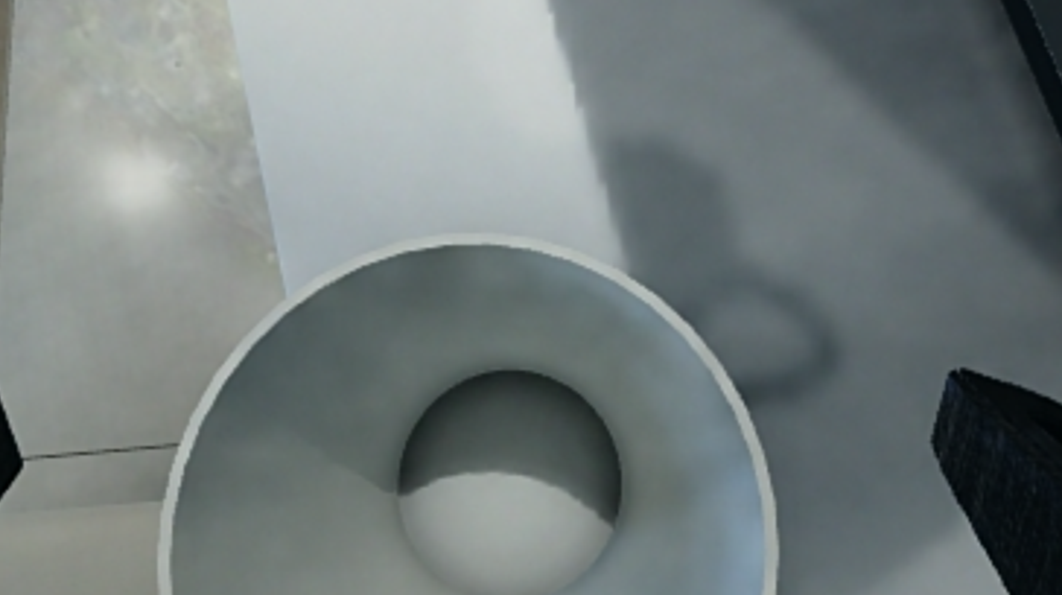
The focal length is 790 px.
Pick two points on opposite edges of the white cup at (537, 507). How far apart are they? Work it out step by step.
Real span ~ 7.7 cm
Endpoints: (164, 507), (776, 507)
Apparent span = 776 - 164 = 612 px
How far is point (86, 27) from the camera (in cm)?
103.4
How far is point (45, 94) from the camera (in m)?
1.014
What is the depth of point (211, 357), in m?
0.942
